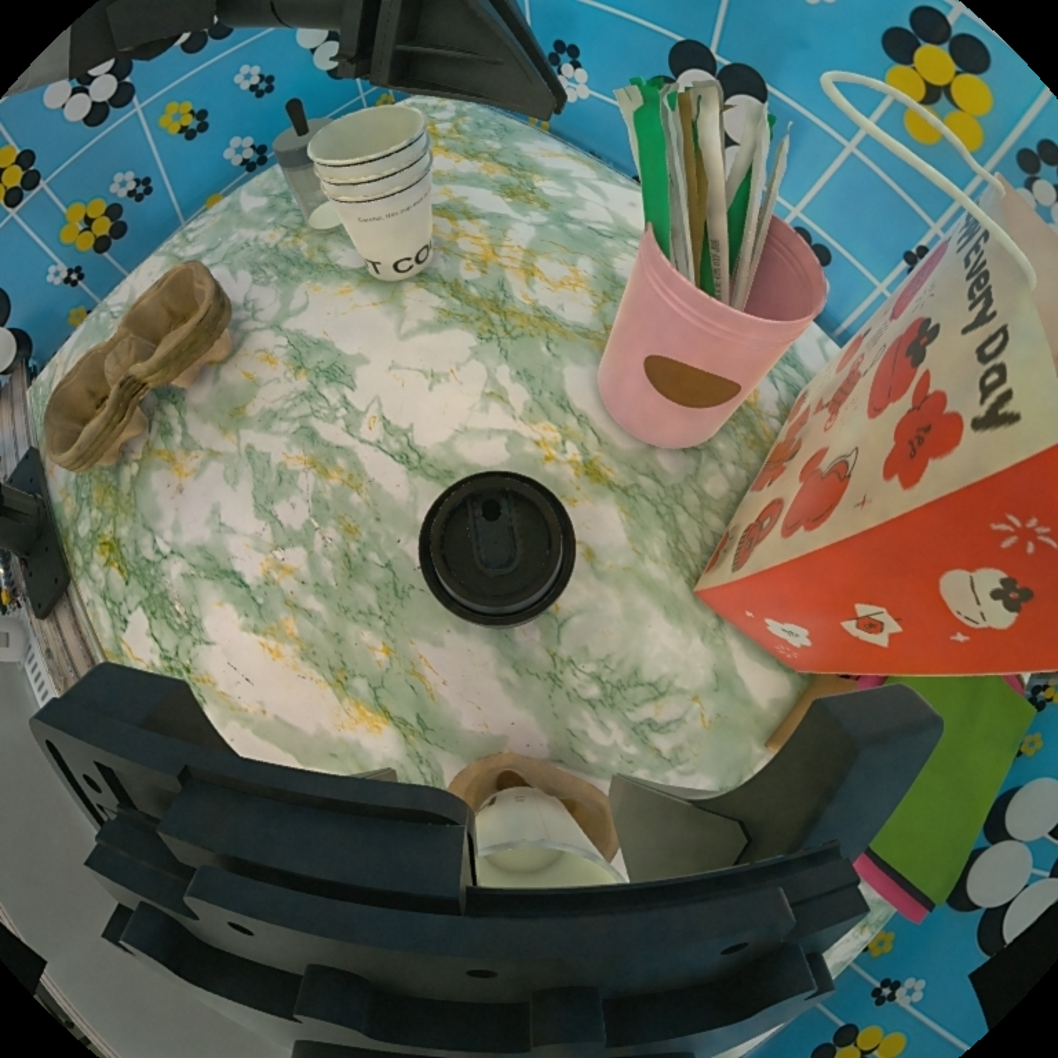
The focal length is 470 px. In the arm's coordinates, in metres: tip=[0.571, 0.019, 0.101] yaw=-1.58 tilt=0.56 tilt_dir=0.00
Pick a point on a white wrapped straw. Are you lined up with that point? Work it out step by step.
White wrapped straw: at (740, 280)
Where the gripper would land: (508, 715)
Offset right in the picture ~ 0.131 m
Offset up in the picture ~ 0.251 m
Picture right, in the arm's axes = (cos(yaw), sin(yaw)) = (cos(-1.58), sin(-1.58)) = (-0.009, -1.000)
Picture up, in the arm's axes = (-sin(yaw), cos(yaw)) = (1.000, -0.009)
Move = offset right * picture right + offset up * picture up = 0.131 * (-0.009, -1.000) + 0.251 * (1.000, -0.009) = (0.250, -0.133) m
Goal = tip + move = (0.571, 0.019) + (0.250, -0.133) = (0.821, -0.114) m
Distance to move = sqrt(0.250**2 + (-0.133)**2) = 0.283 m
Lined up (within 0.02 m)? 0.283 >= 0.02, so no
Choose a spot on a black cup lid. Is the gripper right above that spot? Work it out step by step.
Black cup lid: at (477, 555)
Where the gripper would land: (508, 715)
Offset right in the picture ~ -0.018 m
Offset up in the picture ~ 0.094 m
Picture right, in the arm's axes = (cos(yaw), sin(yaw)) = (cos(-1.58), sin(-1.58)) = (-0.009, -1.000)
Picture up, in the arm's axes = (-sin(yaw), cos(yaw)) = (1.000, -0.009)
Move = offset right * picture right + offset up * picture up = -0.018 * (-0.009, -1.000) + 0.094 * (1.000, -0.009) = (0.094, 0.017) m
Goal = tip + move = (0.571, 0.019) + (0.094, 0.017) = (0.665, 0.036) m
Distance to move = sqrt(0.094**2 + 0.017**2) = 0.096 m
Lined up (within 0.02 m)? 0.096 >= 0.02, so no
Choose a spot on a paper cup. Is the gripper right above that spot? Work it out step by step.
Paper cup: at (382, 143)
Where the gripper would land: (508, 715)
Offset right in the picture ~ -0.115 m
Offset up in the picture ~ 0.413 m
Picture right, in the arm's axes = (cos(yaw), sin(yaw)) = (cos(-1.58), sin(-1.58)) = (-0.009, -1.000)
Picture up, in the arm's axes = (-sin(yaw), cos(yaw)) = (1.000, -0.009)
Move = offset right * picture right + offset up * picture up = -0.115 * (-0.009, -1.000) + 0.413 * (1.000, -0.009) = (0.414, 0.111) m
Goal = tip + move = (0.571, 0.019) + (0.414, 0.111) = (0.985, 0.130) m
Distance to move = sqrt(0.414**2 + 0.111**2) = 0.429 m
Lined up (within 0.02 m)? 0.429 >= 0.02, so no
